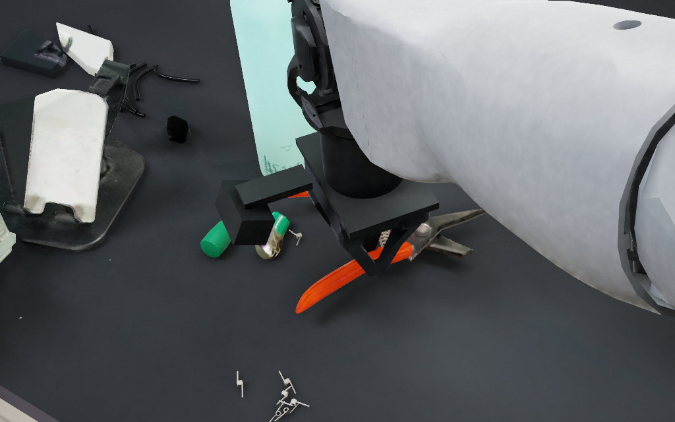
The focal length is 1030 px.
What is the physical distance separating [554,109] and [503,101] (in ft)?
0.102

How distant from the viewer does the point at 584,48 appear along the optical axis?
0.374 m

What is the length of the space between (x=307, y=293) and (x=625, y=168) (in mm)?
450

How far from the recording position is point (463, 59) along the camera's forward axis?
0.433 meters

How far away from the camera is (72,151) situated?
0.812 metres

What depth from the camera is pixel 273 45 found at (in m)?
0.763

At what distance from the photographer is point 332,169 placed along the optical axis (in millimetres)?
688

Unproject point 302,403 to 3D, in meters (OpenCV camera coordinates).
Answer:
(-0.025, 0.136, 0.725)

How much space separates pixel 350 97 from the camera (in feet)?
1.802

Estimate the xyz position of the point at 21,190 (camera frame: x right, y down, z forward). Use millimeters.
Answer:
(-276, -18, 900)

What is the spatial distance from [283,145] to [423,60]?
383mm

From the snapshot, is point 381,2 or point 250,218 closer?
point 381,2

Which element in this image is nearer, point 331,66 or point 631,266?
point 631,266

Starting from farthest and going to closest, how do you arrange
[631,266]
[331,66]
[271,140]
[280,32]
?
[271,140] > [280,32] > [331,66] > [631,266]

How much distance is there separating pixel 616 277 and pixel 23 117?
28.92 inches

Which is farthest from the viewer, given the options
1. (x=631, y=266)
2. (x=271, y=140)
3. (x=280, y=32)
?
(x=271, y=140)

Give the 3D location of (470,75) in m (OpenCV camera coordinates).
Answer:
(0.055, -0.055, 0.421)

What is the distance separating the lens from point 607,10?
404 mm

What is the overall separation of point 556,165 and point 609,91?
31 millimetres

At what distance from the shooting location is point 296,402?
72.6 centimetres

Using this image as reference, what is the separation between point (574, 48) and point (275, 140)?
0.476 metres

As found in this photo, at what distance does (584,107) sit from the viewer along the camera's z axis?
0.356m

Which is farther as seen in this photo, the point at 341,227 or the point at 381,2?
the point at 341,227
